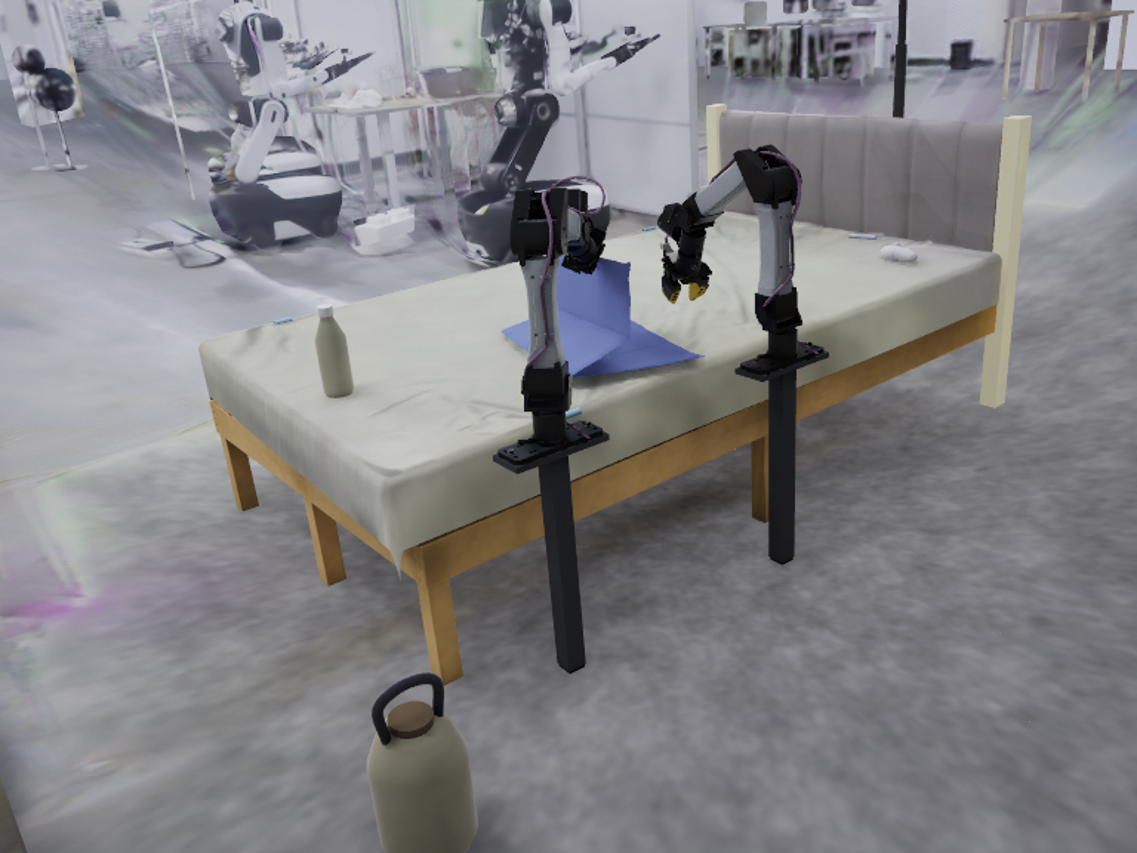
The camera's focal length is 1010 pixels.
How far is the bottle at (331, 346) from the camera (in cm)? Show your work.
True size: about 20.8 cm
Opposite edges: (324, 303), (340, 398)
Size in pixels = sqrt((340 - 324)^2 + (398 - 303)^2) = 96 px
Depth = focal length * true size / size in pixels = 1010 * 20.8 / 96 = 218.8 cm
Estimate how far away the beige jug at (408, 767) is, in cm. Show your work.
True size: about 15.7 cm
Opposite edges: (367, 773), (469, 759)
Size in pixels = sqrt((469 - 367)^2 + (773 - 759)^2) = 103 px
Depth = focal length * true size / size in pixels = 1010 * 15.7 / 103 = 154.0 cm
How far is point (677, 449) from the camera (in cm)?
227.8
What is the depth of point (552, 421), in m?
1.83
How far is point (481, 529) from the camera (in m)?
1.99
